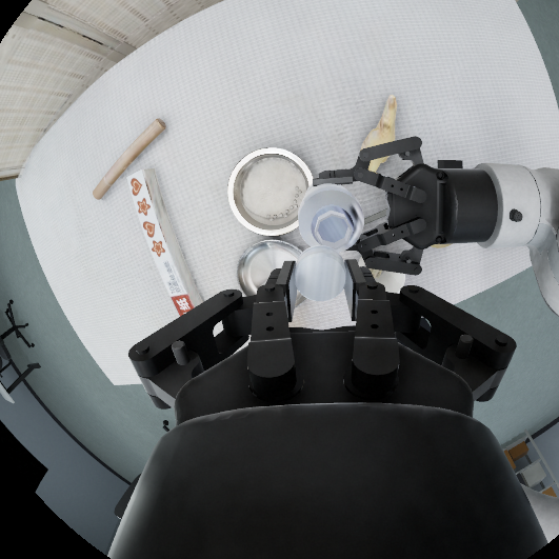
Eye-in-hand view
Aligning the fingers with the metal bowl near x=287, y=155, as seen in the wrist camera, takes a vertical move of 9 centimeters up.
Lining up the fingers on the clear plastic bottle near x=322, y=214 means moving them 0 centimeters right and 3 centimeters up.
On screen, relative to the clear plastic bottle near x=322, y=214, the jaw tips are lower.
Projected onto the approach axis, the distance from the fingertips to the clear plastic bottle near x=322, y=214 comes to 4 centimeters.
